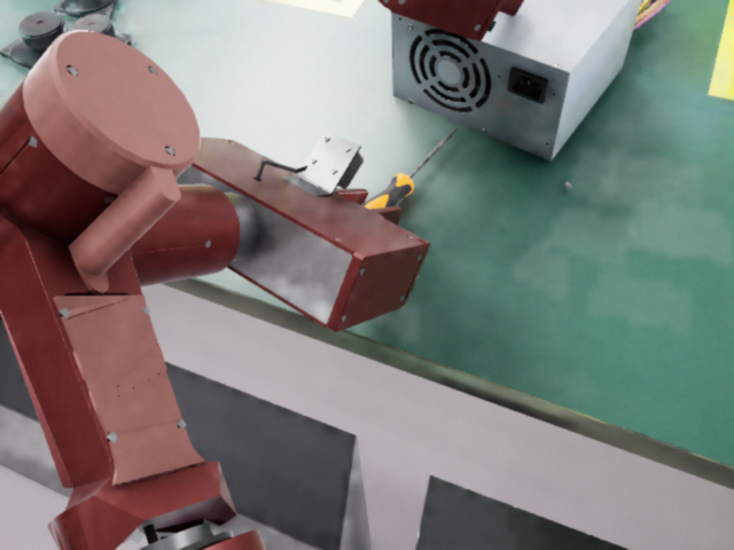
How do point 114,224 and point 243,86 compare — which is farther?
point 243,86

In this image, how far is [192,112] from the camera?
0.804 ft

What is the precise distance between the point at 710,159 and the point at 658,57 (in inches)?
5.20

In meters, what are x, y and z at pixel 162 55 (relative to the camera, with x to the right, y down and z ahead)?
(-0.195, -0.209, 0.683)

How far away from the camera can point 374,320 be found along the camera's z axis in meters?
0.491

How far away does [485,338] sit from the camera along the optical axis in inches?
18.83

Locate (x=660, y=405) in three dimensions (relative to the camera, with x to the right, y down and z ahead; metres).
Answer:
(0.181, 0.081, 0.444)

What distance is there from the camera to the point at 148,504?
7.89 inches

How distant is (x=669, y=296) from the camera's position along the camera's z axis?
49.2cm

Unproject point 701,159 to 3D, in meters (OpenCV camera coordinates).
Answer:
(0.265, -0.091, 0.568)

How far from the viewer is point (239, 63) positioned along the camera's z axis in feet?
2.200

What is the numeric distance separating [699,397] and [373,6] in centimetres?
48.2

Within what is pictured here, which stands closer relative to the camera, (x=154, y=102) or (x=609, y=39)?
(x=154, y=102)

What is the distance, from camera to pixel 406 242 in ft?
1.323

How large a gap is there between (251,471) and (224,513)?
56.9 cm

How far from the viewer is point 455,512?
0.738 m

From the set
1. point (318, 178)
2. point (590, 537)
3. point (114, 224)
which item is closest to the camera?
point (114, 224)

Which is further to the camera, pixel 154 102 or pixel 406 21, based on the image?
pixel 406 21

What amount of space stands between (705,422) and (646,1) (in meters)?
0.417

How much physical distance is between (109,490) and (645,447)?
344 millimetres

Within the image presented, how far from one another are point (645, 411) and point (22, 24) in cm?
62.2

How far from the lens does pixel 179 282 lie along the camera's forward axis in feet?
1.751

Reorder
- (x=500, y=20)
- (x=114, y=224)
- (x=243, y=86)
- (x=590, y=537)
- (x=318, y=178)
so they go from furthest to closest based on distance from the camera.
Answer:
(x=590, y=537), (x=243, y=86), (x=500, y=20), (x=318, y=178), (x=114, y=224)
